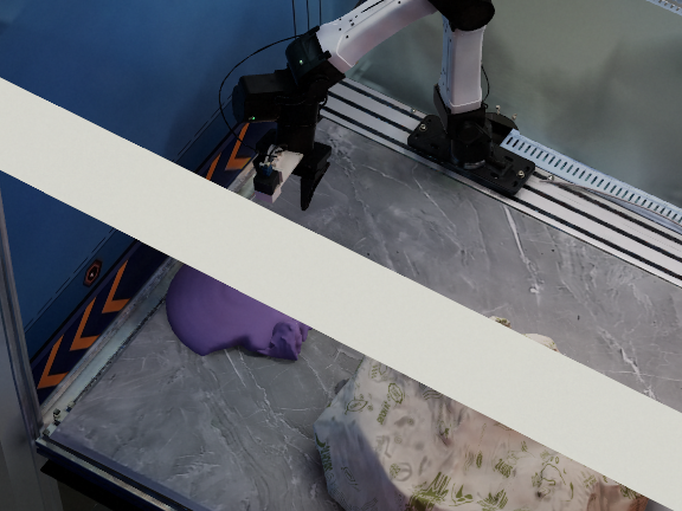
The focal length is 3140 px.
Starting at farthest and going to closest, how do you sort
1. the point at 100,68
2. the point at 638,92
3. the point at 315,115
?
the point at 638,92
the point at 315,115
the point at 100,68

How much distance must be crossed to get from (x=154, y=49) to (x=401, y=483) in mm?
722

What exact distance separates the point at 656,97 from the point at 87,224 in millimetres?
987

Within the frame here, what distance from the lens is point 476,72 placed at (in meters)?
4.748

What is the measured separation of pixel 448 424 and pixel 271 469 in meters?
0.285

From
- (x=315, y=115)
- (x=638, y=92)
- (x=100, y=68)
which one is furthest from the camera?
(x=638, y=92)

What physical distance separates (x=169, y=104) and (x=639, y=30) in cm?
86.7

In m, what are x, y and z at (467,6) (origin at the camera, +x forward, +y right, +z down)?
(4.589, 0.184, -0.364)

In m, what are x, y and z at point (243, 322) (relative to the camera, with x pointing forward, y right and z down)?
(4.720, -0.147, 0.100)

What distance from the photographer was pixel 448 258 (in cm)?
481.8

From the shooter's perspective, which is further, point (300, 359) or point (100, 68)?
point (300, 359)

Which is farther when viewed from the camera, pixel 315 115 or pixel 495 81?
pixel 495 81

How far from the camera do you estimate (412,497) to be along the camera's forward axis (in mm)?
4435

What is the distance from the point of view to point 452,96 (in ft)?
15.650

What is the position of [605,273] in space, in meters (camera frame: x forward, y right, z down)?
(4.793, 0.403, 0.028)

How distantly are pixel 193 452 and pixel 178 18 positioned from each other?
2.087ft

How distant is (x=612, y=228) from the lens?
15.950ft

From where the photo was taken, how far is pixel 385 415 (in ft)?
14.789

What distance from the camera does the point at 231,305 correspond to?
4.736m

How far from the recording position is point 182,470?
4.596 metres

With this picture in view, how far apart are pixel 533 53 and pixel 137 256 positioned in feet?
2.471

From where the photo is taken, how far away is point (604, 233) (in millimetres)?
4846

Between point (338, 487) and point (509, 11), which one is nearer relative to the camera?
point (338, 487)
